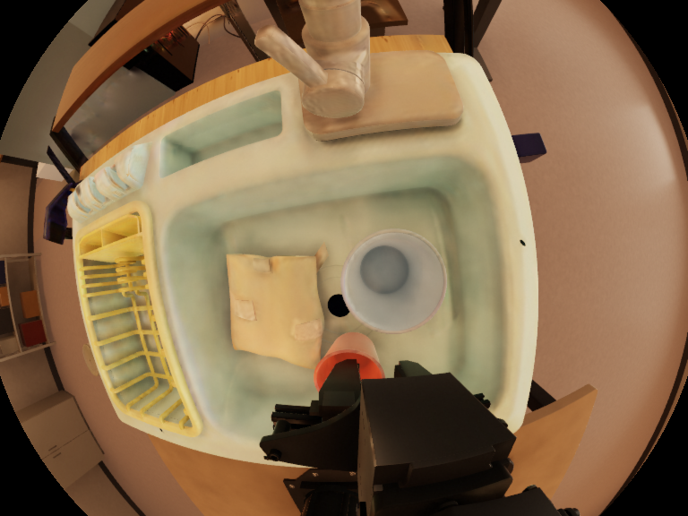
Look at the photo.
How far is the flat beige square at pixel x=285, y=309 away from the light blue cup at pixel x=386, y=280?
7.5 cm
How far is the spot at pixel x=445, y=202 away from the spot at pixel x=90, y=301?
33.4 cm
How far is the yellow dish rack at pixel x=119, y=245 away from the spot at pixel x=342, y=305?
19.1 cm
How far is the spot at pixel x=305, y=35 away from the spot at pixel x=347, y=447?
15.7 cm
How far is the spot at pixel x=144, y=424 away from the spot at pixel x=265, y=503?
28.6 cm
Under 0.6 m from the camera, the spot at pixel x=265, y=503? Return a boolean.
true
